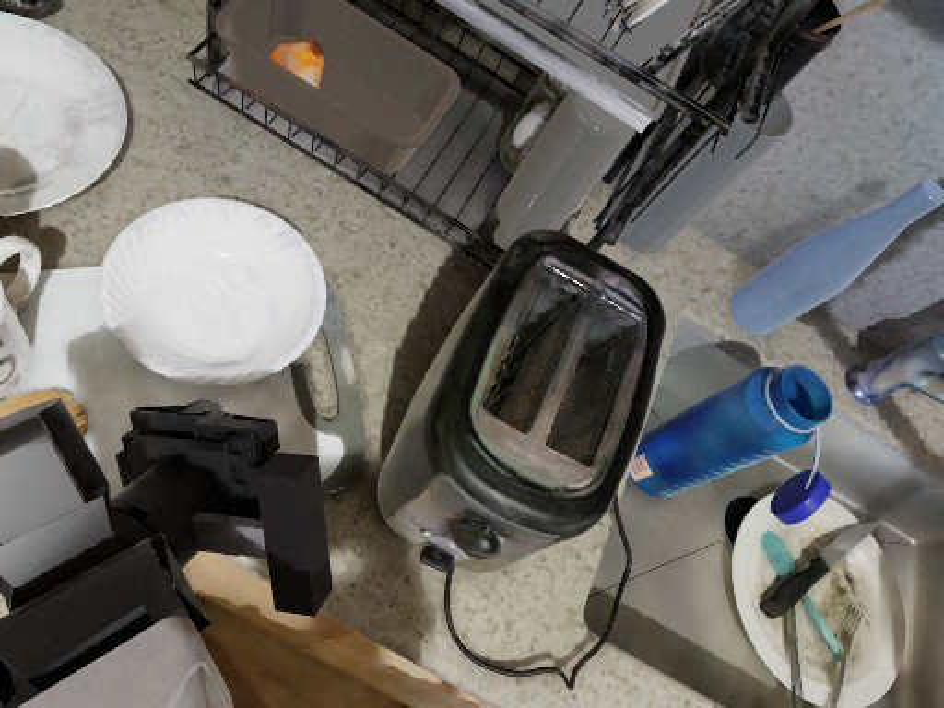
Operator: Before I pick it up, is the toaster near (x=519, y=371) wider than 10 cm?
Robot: Yes.
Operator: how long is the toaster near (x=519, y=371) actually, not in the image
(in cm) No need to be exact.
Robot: 28 cm.
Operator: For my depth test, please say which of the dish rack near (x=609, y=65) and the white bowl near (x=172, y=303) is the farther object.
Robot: The white bowl.
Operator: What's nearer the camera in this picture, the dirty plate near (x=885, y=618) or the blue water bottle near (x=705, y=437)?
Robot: The blue water bottle.
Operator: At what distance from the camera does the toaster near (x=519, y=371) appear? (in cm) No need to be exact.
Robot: 62 cm.
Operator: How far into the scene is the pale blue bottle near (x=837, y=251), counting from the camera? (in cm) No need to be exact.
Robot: 71 cm.
